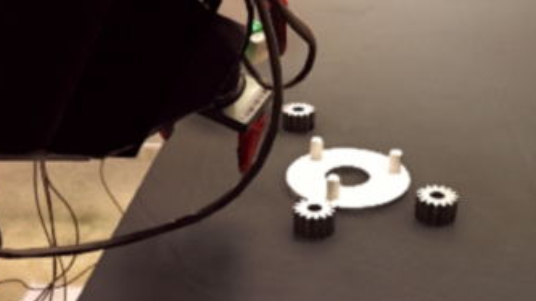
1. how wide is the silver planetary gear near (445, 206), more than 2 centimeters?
yep
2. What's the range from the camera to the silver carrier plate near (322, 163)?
around 84.2 centimeters
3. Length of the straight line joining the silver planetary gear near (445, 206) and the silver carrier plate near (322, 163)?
around 17.2 centimeters
